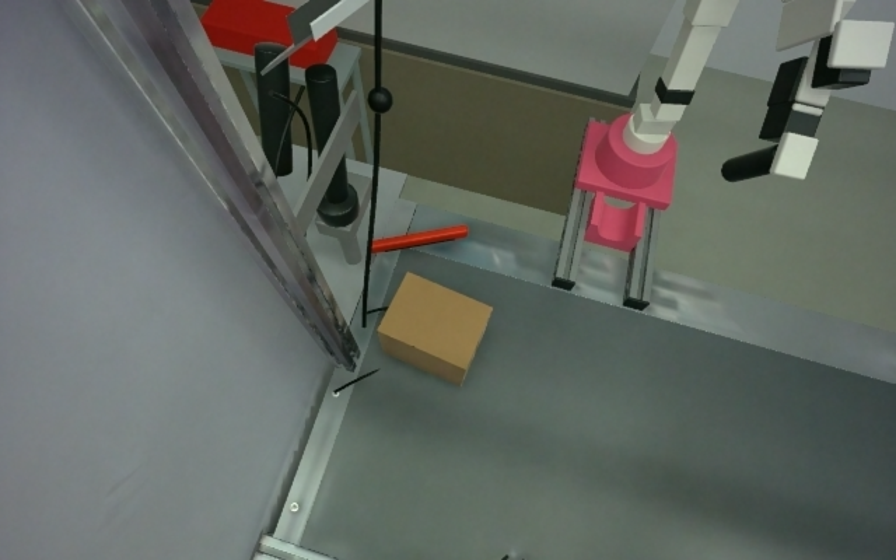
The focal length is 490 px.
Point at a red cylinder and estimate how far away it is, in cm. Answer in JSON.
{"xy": [423, 240], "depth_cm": 73.3}
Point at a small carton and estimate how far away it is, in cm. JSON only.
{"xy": [452, 324], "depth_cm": 59.7}
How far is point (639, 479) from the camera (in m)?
0.629
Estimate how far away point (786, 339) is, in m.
0.713
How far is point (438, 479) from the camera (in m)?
0.620
